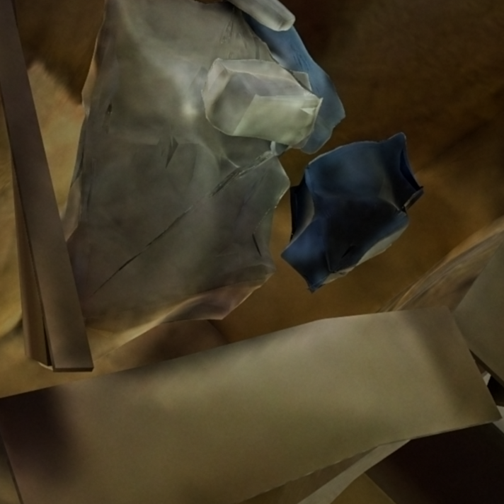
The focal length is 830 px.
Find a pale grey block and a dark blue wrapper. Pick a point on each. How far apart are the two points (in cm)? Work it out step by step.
Pale grey block: pixel (243, 105), depth ~ 19.2 cm
Dark blue wrapper: pixel (330, 242), depth ~ 20.6 cm
Offset across the image ~ 3.9 cm
Depth offset = 20.6 - 19.2 = 1.4 cm
Straight-line distance = sqrt(offset across the image**2 + depth offset**2) = sqrt(3.9**2 + 1.4**2) = 4.1 cm
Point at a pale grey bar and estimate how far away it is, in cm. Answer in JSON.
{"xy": [280, 18], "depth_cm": 23.7}
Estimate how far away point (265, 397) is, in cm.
11.0
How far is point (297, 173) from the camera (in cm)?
44.0
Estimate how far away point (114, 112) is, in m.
0.202
